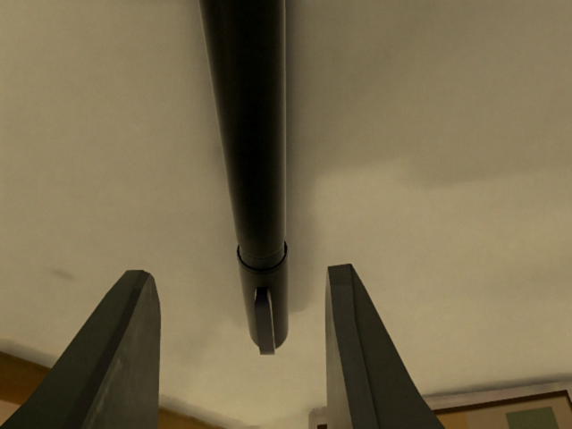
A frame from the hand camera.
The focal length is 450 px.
measured distance the black pen at (253, 47) to the black cylinder at (267, 287): 6 cm.
closer: the black cylinder at (267, 287) or the surface at (377, 366): The surface at (377, 366).
distance camera to the black pen at (253, 47): 5 cm.
distance from the surface at (104, 363) to the surface at (377, 366): 4 cm.
range the surface at (379, 336) to the surface at (236, 172): 3 cm.
distance camera to the surface at (379, 336): 7 cm.
the surface at (236, 172) observed depth: 7 cm.
